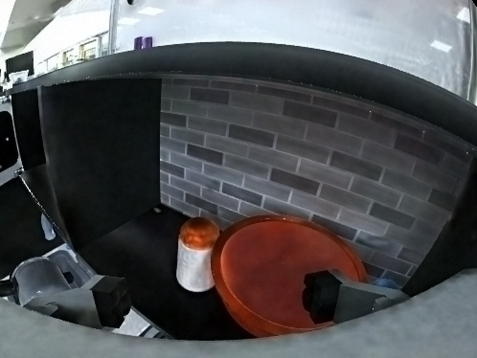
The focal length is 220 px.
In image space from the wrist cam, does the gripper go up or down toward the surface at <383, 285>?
down
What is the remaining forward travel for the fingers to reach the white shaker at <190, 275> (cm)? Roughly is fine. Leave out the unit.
6
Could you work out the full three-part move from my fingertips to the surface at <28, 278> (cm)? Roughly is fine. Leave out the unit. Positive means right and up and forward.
-35, -13, 18
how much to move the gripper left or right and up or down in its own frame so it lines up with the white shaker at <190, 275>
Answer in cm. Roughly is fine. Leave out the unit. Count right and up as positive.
-2, -2
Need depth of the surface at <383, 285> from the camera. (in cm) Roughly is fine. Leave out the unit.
10
